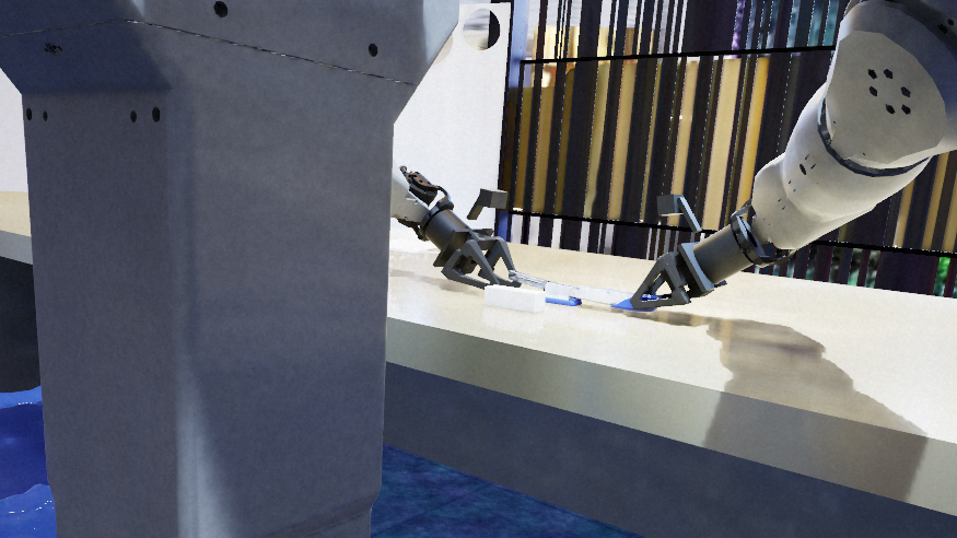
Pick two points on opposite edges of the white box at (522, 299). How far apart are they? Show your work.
Physical size ≈ 8.0 cm
Edge pixels: (484, 294), (544, 302)
Size in the image = √((544 − 484)² + (302 − 294)²) = 61 px
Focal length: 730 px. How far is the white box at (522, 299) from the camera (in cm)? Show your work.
Depth = focal length × physical size ÷ size in the image = 730 × 8.0 ÷ 61 = 95.7 cm
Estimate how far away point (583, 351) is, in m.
0.73
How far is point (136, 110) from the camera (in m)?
0.39
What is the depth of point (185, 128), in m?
0.37
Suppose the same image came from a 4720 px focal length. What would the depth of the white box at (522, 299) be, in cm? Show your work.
Depth = focal length × physical size ÷ size in the image = 4720 × 8.0 ÷ 61 = 619.0 cm
